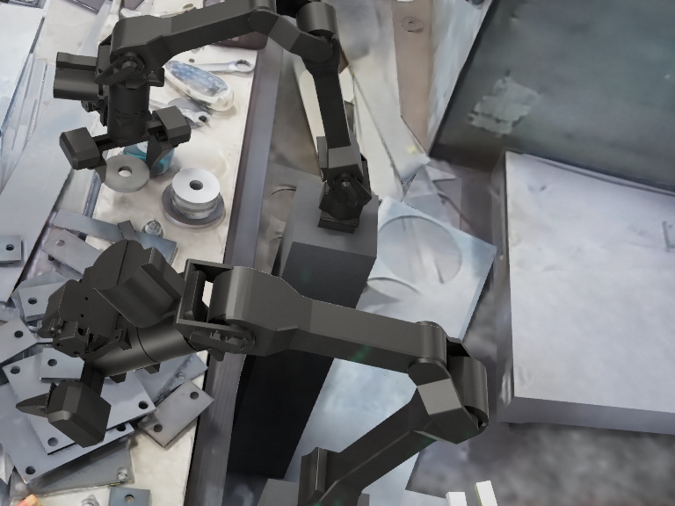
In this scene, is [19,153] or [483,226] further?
[483,226]

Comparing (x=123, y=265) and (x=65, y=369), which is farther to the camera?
(x=65, y=369)

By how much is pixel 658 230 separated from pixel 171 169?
68.76 inches

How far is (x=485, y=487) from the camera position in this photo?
2.310 metres

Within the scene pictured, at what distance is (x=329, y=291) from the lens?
1686 mm

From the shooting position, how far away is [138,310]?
888 mm

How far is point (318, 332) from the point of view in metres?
0.915

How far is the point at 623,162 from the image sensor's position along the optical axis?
2.983m

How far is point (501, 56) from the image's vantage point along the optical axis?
2710mm

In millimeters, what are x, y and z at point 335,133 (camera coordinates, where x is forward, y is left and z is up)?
(1471, 3, 176)

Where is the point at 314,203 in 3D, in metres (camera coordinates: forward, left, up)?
(1.656, 0.039, 0.083)

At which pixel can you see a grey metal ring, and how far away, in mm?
(118, 162), 1538 mm

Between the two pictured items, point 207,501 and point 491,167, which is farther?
point 491,167

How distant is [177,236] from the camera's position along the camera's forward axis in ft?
5.055

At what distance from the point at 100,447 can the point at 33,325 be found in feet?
0.795

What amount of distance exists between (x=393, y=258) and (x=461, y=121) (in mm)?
494

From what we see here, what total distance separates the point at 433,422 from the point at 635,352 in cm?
172.0

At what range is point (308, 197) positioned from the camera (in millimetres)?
1662
